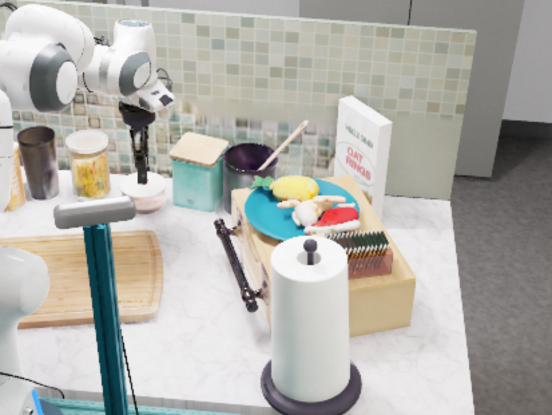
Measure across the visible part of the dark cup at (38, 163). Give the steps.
Physical size ≈ 18.6 cm
Opposite edges: (35, 126), (41, 200)
Size in pixels = √((41 − 35)² + (200 − 126)²) = 74 px
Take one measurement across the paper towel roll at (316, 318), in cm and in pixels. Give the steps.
Physical size ≈ 14.1 cm
Opposite edges: (271, 319), (348, 318)
Size in pixels = √((348 − 271)² + (319 − 318)²) = 77 px
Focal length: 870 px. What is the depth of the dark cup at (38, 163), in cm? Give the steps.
Depth = focal length × physical size / size in pixels = 870 × 18.6 / 74 = 218.7 cm
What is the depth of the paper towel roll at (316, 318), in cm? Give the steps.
Depth = focal length × physical size / size in pixels = 870 × 14.1 / 77 = 159.3 cm
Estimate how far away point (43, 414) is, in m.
1.586
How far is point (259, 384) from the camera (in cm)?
168.1
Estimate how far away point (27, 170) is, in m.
2.120
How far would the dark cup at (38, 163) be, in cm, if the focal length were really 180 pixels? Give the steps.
Depth = focal length × physical size / size in pixels = 180 × 18.6 / 74 = 45.2 cm
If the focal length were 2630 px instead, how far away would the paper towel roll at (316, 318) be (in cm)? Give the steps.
Depth = focal length × physical size / size in pixels = 2630 × 14.1 / 77 = 481.6 cm
